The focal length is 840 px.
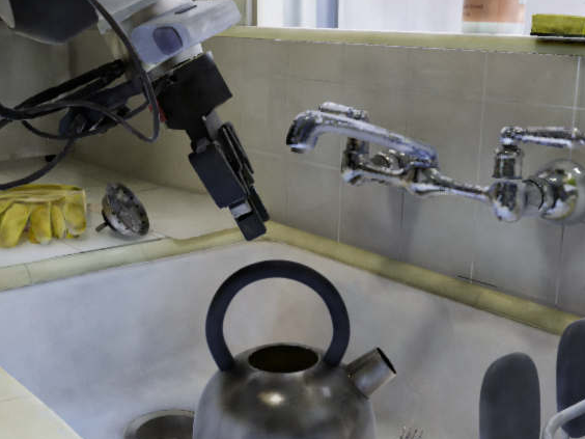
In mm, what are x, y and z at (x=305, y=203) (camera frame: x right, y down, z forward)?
(18, -21, 1135)

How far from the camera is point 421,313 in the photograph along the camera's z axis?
3.150ft

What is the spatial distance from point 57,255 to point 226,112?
35.8 cm

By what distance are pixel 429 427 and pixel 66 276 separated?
1.509 ft

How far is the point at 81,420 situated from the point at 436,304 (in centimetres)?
44.3

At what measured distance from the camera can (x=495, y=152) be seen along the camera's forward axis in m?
0.761

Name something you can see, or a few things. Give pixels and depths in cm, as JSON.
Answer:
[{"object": "steel strainer", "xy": [136, 220], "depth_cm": 113.8}, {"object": "faucet spout", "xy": [317, 126], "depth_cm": 76.6}, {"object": "faucet lever", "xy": [566, 141], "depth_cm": 71.4}, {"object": "yellow gloves", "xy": [14, 211], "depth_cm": 109.4}, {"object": "metal kettle", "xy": [252, 418], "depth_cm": 78.2}, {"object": "grey drying rack", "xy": [581, 353], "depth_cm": 40.5}]

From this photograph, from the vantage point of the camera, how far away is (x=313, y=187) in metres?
1.117

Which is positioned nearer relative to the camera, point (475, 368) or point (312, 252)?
point (475, 368)

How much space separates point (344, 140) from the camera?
41.65 inches

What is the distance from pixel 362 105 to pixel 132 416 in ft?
1.551

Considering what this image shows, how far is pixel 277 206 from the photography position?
3.883 ft

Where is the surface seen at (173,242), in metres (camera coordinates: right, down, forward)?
(-0.157, 0.030, 1.102)

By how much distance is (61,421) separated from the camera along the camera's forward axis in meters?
0.595

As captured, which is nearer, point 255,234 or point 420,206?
point 255,234

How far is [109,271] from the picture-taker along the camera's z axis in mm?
1034

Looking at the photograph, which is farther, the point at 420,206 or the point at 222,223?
the point at 222,223

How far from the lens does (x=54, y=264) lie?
999 millimetres
